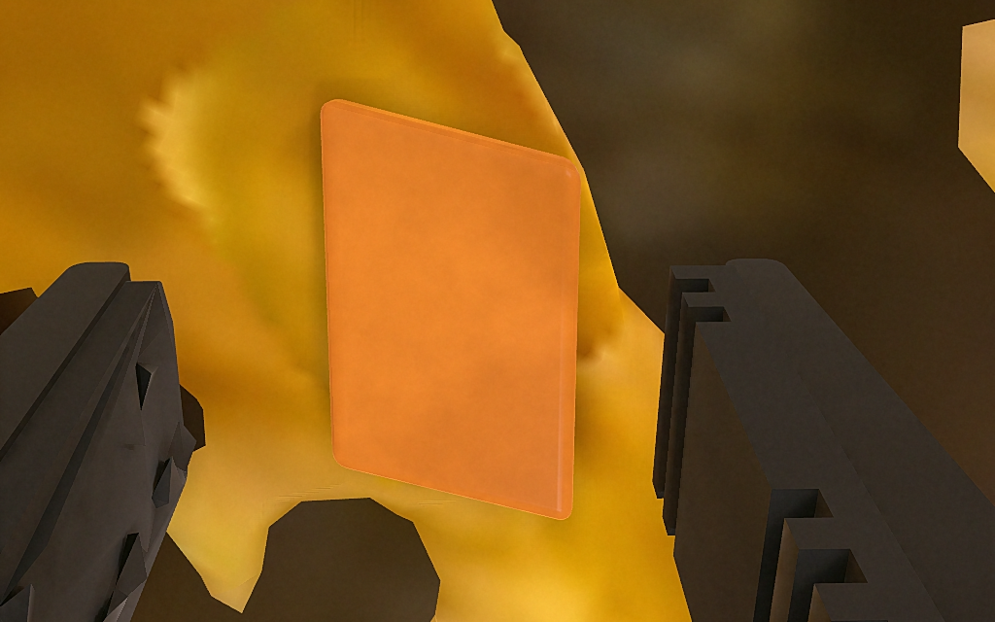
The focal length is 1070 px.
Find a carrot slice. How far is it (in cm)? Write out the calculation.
Position in the image: (425, 351)
Opposite edges: (442, 491), (451, 127)
Apparent span = √((451 − 442)² + (491 − 127)²) = 364 px
Physical span ≈ 2.8 cm
Distance = focal length × physical span / apparent span = 1070 × 2.8 / 364 = 8.2 cm
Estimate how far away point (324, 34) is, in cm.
7.7
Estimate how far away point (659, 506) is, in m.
0.10
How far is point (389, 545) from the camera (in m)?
0.11
